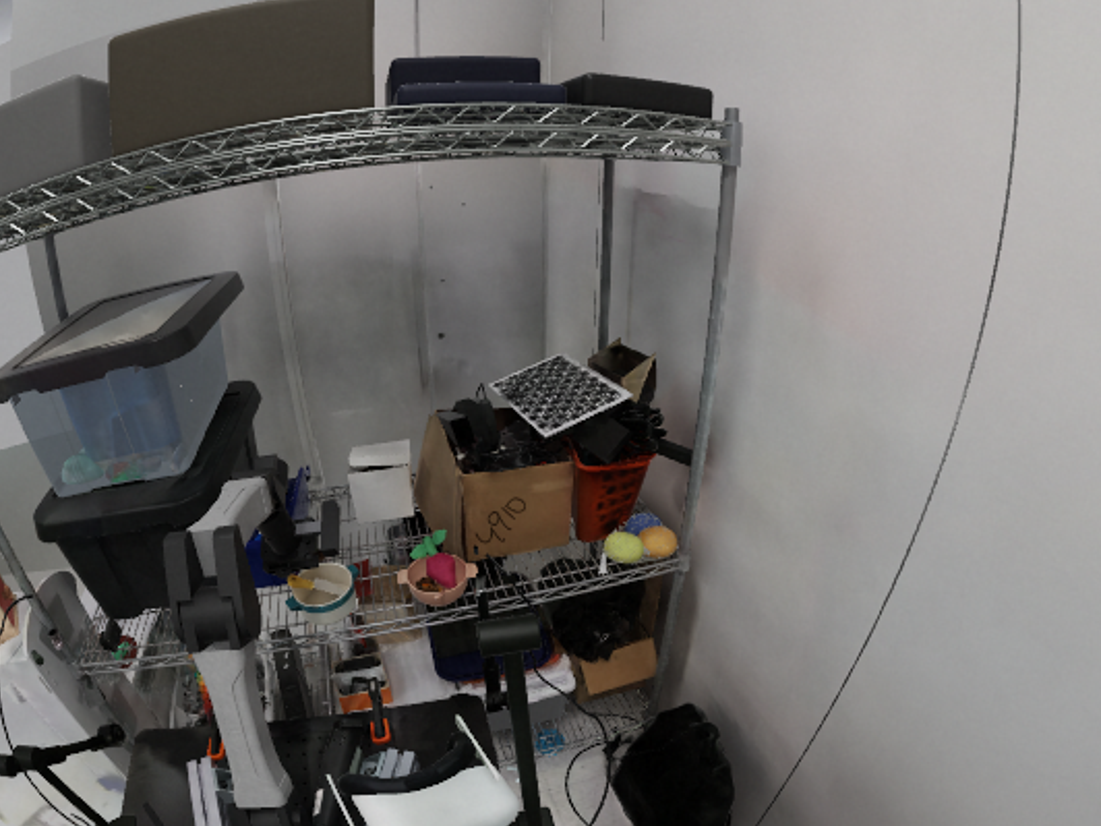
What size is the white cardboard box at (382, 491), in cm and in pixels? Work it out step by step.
True size ≈ 17.5 cm
Edge pixels: (376, 445), (387, 519)
Size in the image = √((387 − 376)² + (519 − 445)²) = 75 px
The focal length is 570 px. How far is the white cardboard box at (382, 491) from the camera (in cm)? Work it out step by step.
Depth = focal length × true size ÷ size in the image = 570 × 17.5 ÷ 75 = 133.0 cm
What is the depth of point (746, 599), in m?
1.13
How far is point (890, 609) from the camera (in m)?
0.75
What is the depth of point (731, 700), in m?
1.24
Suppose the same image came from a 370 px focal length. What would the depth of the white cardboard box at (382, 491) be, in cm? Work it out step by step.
Depth = focal length × true size ÷ size in the image = 370 × 17.5 ÷ 75 = 86.3 cm
